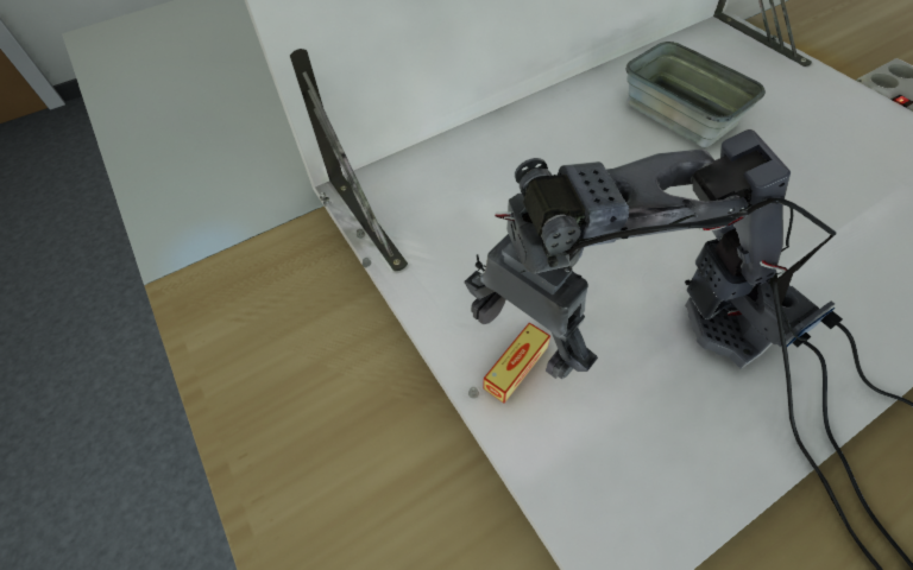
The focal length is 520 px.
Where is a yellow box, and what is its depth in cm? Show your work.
Location: (527, 353)
Edge pixels: (491, 394), (541, 330)
Span in pixels = √((541 − 491)² + (394 − 330)²) = 81 px
Actual span ≈ 8.4 cm
Distance = focal length × actual span ÷ span in pixels = 520 × 8.4 ÷ 81 = 53.9 cm
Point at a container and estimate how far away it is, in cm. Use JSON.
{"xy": [658, 75], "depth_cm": 79.8}
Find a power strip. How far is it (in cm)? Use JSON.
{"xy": [896, 77], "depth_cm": 79.7}
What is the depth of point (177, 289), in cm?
63.9
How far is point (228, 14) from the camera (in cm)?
101.0
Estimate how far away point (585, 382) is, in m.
0.532
